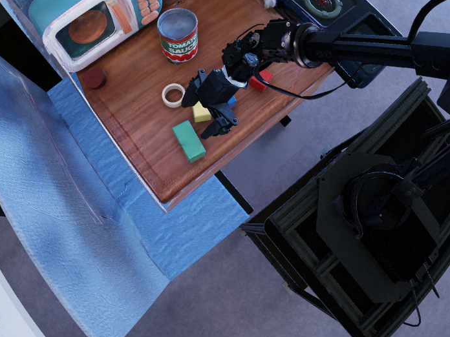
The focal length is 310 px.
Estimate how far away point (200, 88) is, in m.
0.418
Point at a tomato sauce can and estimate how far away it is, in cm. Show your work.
Position in the image: (174, 33)
Edge pixels: (160, 40), (197, 31)
Size in pixels = sqrt((197 - 160)^2 + (40 - 31)^2) = 38 px
Real size ≈ 6.5 cm
Distance from the camera = focal length * real size / size in pixels = 310 * 6.5 / 38 = 53.0 cm
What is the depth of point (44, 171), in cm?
52.2
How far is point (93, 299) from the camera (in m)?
0.398
